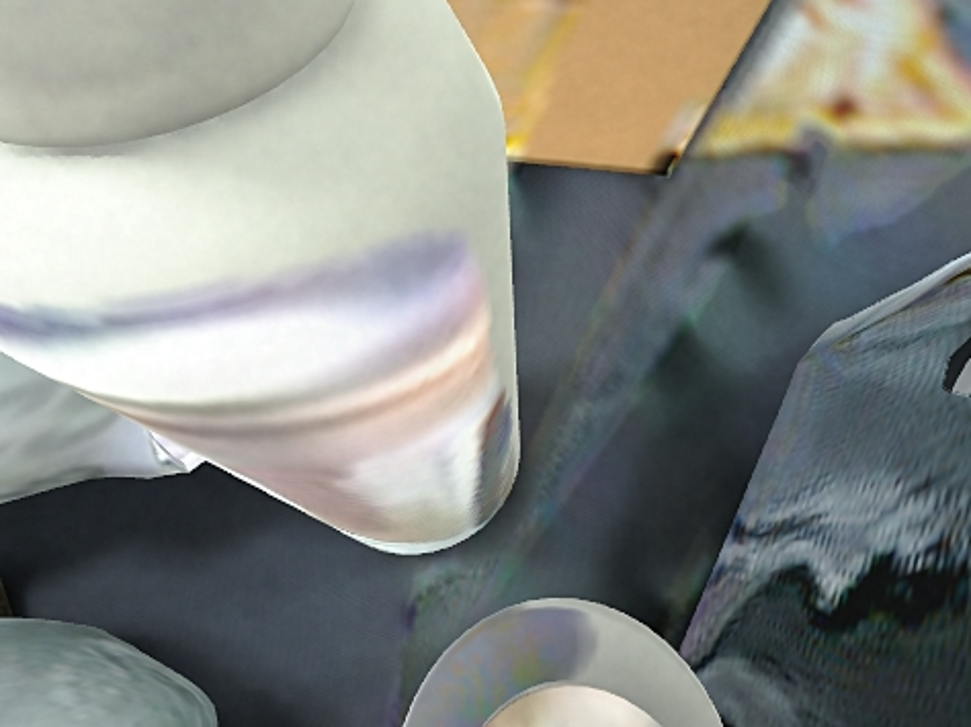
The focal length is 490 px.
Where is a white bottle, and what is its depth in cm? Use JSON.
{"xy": [183, 293], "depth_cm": 5.6}
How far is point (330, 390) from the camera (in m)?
0.074
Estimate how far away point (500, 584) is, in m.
0.202
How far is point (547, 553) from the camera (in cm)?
20.7
